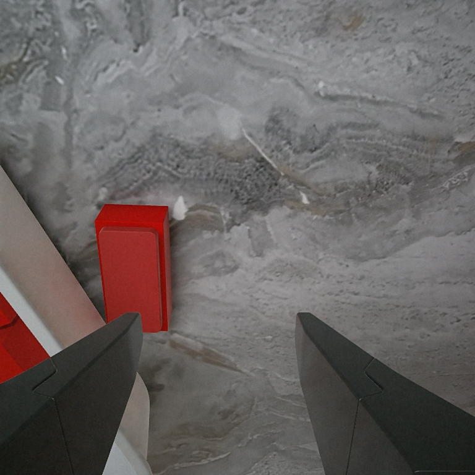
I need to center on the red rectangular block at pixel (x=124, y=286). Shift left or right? Left.
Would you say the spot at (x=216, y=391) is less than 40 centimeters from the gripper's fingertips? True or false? True.
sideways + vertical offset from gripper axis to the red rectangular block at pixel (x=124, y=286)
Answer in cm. Left: 4.9 centimeters, then down: 4.1 centimeters.
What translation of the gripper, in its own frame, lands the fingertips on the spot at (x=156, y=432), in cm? Left: 4.8 centimeters, then down: 17.3 centimeters, then forward: 10.3 centimeters.
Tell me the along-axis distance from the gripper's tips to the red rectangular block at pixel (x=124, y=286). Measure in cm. 8.0 centimeters.
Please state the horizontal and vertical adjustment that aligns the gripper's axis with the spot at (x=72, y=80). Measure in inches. Left: 2.6 inches, then up: 2.0 inches.
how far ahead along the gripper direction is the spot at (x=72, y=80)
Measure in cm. 10.3 centimeters.
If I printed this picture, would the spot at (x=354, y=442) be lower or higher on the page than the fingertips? Lower.
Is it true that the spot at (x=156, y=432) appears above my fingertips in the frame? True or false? False.
